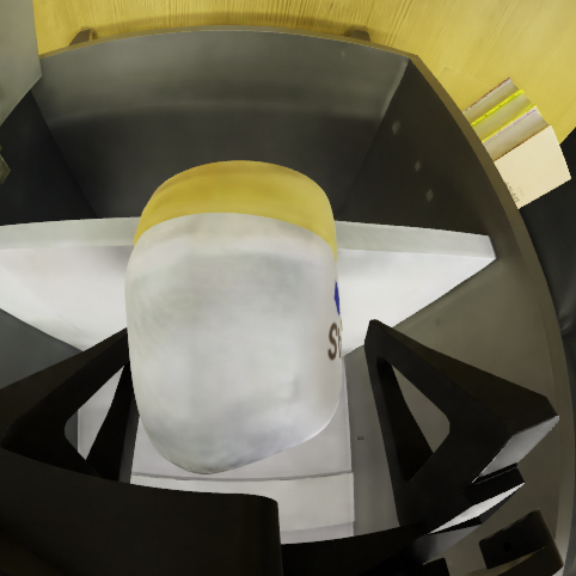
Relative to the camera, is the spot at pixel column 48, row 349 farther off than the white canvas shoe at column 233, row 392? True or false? True.
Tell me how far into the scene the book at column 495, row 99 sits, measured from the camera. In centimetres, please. 32.8 cm.
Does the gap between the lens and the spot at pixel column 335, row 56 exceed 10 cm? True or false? True.
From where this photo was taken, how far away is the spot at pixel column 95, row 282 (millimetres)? 149 mm.
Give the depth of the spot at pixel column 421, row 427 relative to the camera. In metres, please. 0.211 m.
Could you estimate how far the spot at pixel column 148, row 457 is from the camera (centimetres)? 31.8 cm.
